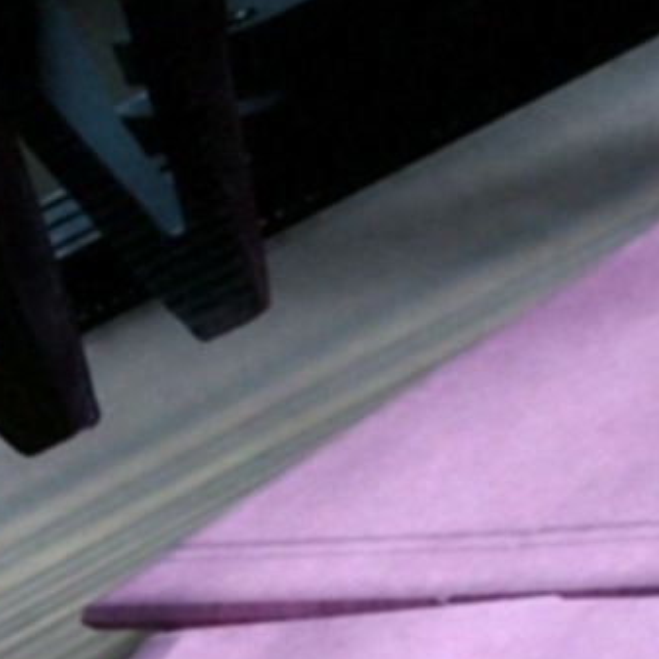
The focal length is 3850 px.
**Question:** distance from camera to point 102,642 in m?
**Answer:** 0.57 m

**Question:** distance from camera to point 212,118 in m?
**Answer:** 0.52 m

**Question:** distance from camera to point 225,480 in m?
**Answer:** 0.62 m

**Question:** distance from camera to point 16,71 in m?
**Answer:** 0.54 m

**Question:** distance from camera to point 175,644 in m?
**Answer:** 0.52 m

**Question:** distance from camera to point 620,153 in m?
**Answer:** 0.73 m

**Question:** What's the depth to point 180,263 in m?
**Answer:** 0.54 m

